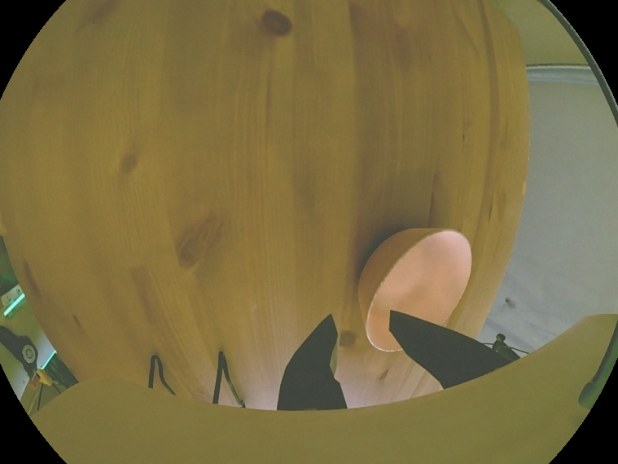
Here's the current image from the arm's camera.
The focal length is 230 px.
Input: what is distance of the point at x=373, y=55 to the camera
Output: 14.6 centimeters
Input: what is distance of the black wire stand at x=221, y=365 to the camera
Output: 17.3 centimeters
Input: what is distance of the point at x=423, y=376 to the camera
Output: 36.1 centimeters
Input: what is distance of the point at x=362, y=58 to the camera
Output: 14.5 centimeters
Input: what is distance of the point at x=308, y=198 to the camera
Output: 17.2 centimeters
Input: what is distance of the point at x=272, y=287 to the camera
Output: 18.8 centimeters
